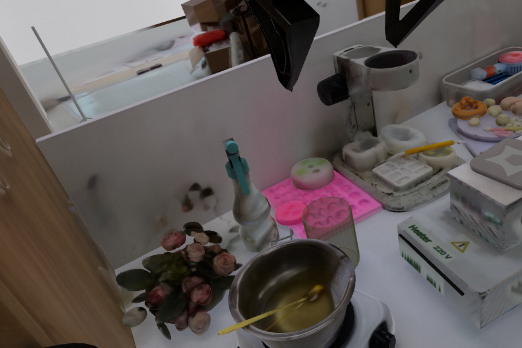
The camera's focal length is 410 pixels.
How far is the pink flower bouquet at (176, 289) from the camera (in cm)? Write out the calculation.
Actual span: about 12.0 cm
Edge pixels: (151, 313), (222, 248)
Apparent span = sqrt((222 - 151)^2 + (313 - 248)^2) = 96 px
Distance from the camera = focal length * actual span / apparent span = 410 * 12.0 / 96 = 51.2 cm
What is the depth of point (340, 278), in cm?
40.5
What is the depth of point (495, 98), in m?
0.810
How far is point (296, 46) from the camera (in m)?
0.220
